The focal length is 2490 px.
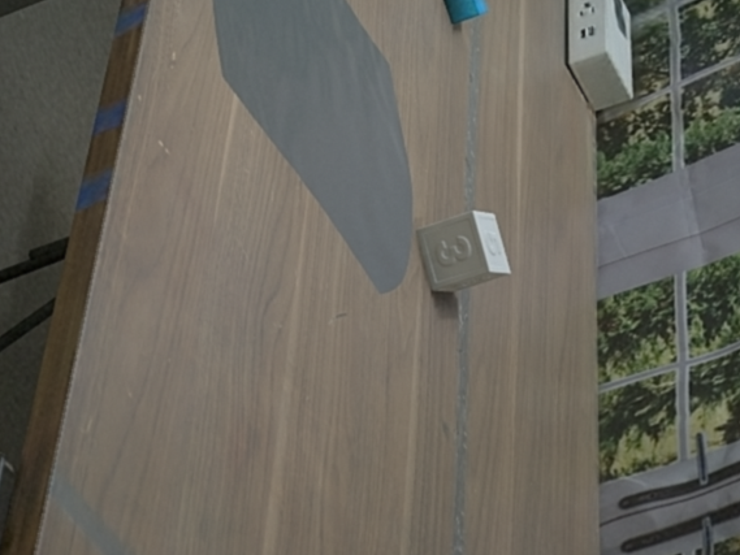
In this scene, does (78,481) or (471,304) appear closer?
(78,481)

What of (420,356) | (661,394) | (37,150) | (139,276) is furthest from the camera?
(37,150)

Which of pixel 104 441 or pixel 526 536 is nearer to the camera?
pixel 104 441

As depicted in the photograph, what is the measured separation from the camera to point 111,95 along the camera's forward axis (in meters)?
1.582

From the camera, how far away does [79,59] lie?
139.01 inches

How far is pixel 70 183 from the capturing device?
339.1 cm

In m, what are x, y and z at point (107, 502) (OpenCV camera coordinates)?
(-0.146, 0.125, 1.387)

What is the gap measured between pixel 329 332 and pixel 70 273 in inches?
12.88

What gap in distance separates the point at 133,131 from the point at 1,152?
171.5 centimetres

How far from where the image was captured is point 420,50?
212.5cm

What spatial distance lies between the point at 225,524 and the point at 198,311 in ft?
0.462

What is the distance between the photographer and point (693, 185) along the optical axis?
243.5cm

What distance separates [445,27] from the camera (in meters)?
2.206

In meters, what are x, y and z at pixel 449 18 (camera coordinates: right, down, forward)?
(0.071, -0.231, 2.224)

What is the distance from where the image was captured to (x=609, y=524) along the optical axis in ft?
7.133

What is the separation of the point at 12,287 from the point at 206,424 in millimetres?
1669

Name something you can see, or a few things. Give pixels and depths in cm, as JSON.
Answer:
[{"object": "white block", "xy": [472, 256], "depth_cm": 195.7}, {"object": "white box", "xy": [598, 38], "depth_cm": 253.3}]

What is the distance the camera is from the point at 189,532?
146.7cm
